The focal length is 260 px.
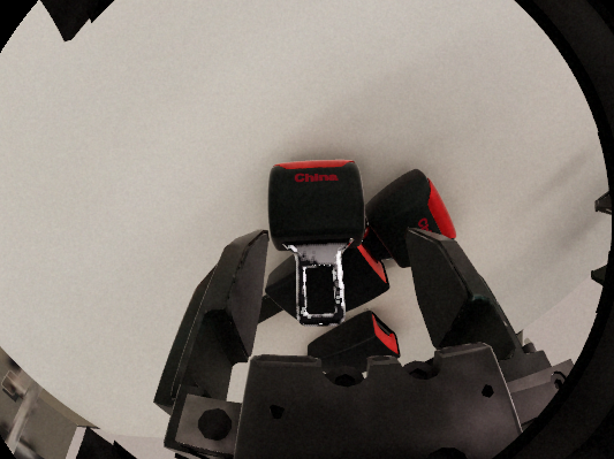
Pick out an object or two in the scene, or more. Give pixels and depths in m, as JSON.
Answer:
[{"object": "black seat belt extender", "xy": [313, 220], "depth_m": 0.119}]

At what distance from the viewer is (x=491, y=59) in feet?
0.363

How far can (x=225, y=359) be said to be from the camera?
0.067m

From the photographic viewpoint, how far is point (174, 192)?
0.160m

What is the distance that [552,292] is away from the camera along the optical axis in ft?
0.676

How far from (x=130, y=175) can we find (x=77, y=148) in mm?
63

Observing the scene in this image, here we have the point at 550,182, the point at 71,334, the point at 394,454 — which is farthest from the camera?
the point at 71,334

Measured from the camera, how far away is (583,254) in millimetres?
180

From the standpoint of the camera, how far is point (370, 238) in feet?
0.513

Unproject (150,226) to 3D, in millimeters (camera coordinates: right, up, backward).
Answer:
(-121, 4, -172)

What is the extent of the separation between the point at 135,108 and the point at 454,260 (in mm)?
194

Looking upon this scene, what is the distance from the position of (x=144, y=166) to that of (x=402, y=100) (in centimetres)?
17.2

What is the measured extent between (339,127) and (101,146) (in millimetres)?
171

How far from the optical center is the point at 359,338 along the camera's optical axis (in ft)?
0.601

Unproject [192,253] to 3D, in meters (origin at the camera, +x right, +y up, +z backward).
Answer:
(-0.088, -0.018, -0.183)

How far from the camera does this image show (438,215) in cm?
13.4

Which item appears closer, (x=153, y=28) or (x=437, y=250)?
(x=437, y=250)

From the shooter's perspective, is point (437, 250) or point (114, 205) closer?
point (437, 250)
